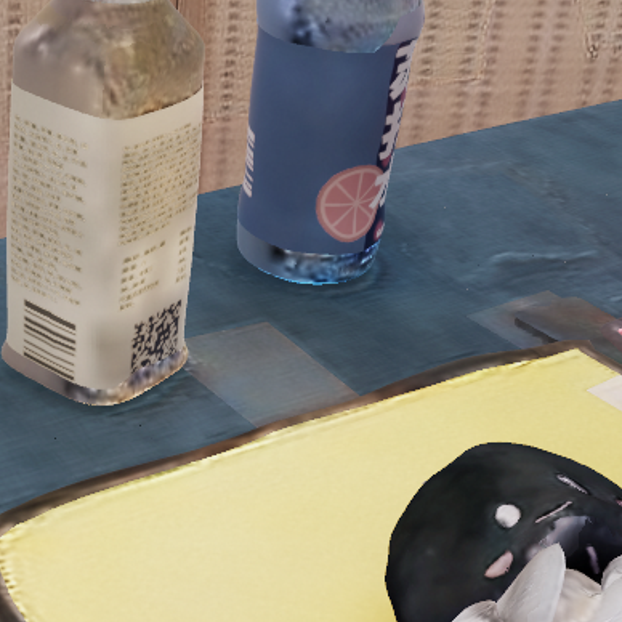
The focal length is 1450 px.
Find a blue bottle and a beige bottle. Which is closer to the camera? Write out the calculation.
Blue bottle: pixel (319, 0), depth: about 59.0 cm
Beige bottle: pixel (138, 186), depth: about 51.9 cm
Compare the depths: 51.9 < 59.0
Answer: beige bottle
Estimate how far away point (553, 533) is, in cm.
39.1
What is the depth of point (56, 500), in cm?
50.5
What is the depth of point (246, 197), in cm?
65.9
